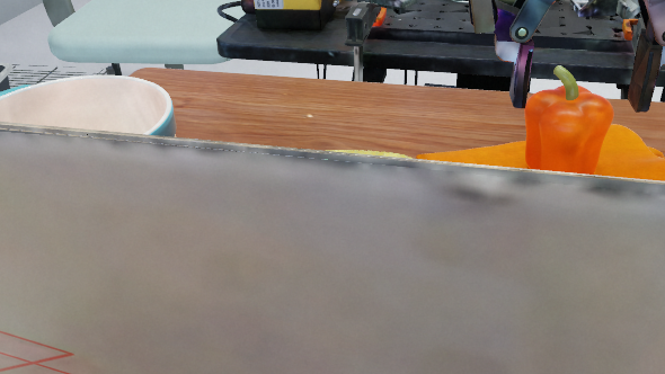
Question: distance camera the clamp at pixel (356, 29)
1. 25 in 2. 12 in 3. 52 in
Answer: 1

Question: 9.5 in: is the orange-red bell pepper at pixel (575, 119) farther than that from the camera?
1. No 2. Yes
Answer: 2

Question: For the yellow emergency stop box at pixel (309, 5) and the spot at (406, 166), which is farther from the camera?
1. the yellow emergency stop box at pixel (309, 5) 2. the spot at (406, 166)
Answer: 1

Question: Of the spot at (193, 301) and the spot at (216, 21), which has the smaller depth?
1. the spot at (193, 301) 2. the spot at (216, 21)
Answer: 1

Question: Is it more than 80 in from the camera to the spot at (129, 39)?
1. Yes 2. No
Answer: 2

